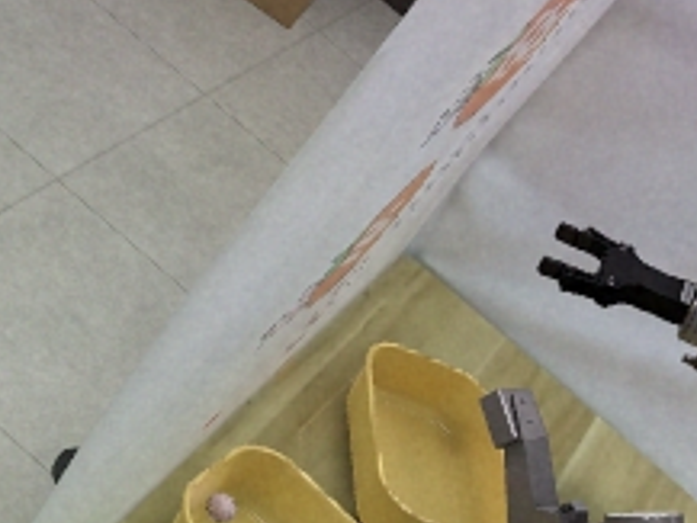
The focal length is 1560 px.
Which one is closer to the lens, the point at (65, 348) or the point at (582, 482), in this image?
The point at (582, 482)
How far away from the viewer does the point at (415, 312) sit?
1.86m
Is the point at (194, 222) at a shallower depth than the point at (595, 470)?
No
